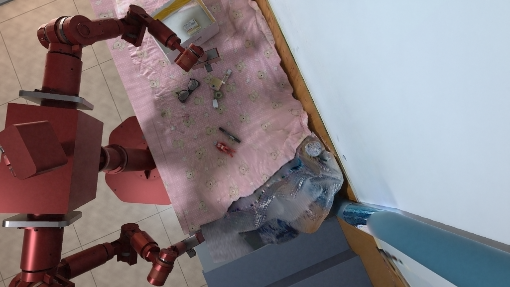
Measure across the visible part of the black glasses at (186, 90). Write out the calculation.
Physical span: about 14.5 cm
Endpoints: (178, 99), (197, 80)
Span in the image = sqrt((197 - 178)^2 + (99 - 80)^2) = 27 px
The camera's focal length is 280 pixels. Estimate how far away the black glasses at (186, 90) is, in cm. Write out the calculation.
Depth = focal length * physical span / span in the image = 280 * 14.5 / 27 = 150.4 cm
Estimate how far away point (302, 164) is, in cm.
146.0
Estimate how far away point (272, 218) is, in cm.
140.6
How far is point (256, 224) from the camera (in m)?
1.415
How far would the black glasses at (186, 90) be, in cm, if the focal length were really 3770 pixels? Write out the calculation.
Depth = focal length * physical span / span in the image = 3770 * 14.5 / 27 = 2024.6 cm
